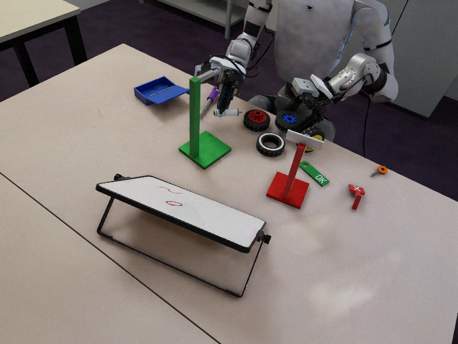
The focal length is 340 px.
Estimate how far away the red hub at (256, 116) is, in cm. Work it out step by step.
Actual span ≈ 5.0 cm
Endpoints: (248, 116), (266, 116)
Apparent span = 266 - 248 = 18 px
Depth = focal length · actual span / apparent span = 340 · 5.0 / 18 = 94.4 cm
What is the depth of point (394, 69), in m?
2.231
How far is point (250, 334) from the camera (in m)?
0.558
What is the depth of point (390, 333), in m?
0.578
